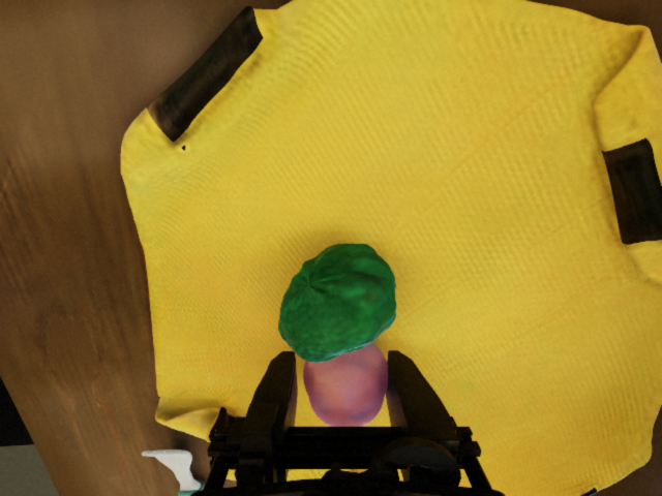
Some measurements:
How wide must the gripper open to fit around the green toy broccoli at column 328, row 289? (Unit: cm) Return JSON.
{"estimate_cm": 5.0}
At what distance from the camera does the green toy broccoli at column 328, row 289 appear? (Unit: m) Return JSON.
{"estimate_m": 0.108}
